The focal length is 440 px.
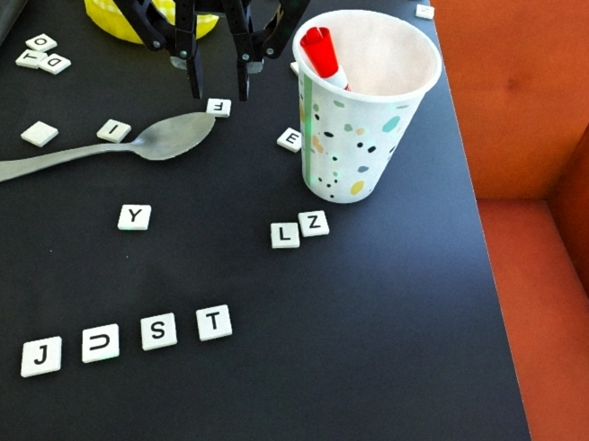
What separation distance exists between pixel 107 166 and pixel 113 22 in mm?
164

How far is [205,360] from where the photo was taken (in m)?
0.260

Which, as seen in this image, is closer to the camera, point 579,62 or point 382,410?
point 382,410

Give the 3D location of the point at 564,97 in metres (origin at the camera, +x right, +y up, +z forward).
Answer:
(0.494, 0.226, 0.796)

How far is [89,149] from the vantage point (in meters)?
0.335

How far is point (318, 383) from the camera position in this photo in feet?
0.840

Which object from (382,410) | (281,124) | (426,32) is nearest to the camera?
(382,410)

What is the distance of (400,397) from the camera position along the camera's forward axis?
254 mm

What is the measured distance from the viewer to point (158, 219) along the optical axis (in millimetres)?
316

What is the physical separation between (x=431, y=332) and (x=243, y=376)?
4.75 inches

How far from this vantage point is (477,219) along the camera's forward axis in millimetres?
335

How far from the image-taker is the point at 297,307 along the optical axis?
0.929ft

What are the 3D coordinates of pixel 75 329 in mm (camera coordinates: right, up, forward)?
(-129, -65, 266)

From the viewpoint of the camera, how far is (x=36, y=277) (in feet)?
0.932

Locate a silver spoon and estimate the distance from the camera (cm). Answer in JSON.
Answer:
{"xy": [147, 145], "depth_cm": 35.2}

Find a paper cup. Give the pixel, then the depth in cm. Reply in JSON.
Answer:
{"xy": [385, 51], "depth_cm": 30.0}

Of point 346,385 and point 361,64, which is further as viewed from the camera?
point 361,64

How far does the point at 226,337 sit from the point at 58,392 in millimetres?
94

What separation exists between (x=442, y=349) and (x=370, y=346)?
0.150 feet
